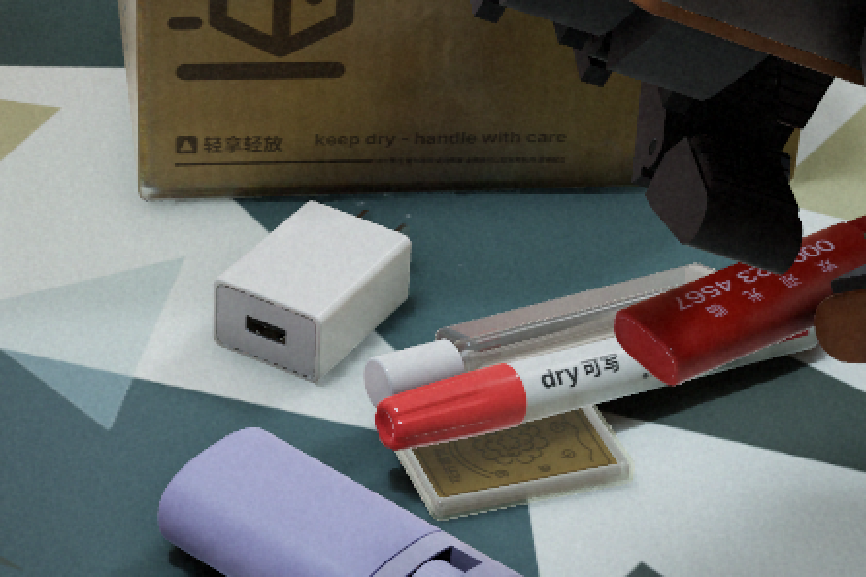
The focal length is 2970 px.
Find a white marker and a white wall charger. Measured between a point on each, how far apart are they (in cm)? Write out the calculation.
White marker: at (579, 381), depth ≈ 77.8 cm
White wall charger: at (352, 286), depth ≈ 80.2 cm
Gap across the image ≈ 6.6 cm
Depth gap = 80.2 - 77.8 = 2.4 cm
Total distance = √(gap across the image² + depth gap²) = √(6.6² + 2.4²) = 7.0 cm
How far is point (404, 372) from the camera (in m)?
0.770
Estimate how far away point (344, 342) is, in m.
0.806
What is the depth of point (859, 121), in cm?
93.3
